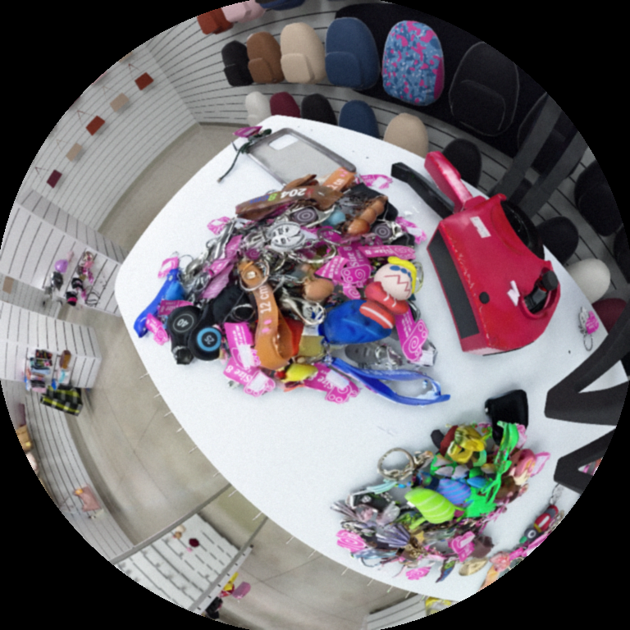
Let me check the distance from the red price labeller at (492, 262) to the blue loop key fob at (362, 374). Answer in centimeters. About 14.3 cm.
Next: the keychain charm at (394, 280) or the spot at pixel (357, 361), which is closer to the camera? The keychain charm at (394, 280).
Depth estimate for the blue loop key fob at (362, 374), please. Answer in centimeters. About 16.6 cm.
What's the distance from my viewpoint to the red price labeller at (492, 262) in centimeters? About 13.7 cm.
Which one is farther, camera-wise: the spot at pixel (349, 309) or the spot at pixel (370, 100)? The spot at pixel (370, 100).
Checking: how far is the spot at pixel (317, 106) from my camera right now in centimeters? About 103.9 cm.
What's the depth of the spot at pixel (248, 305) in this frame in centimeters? About 17.5 cm.
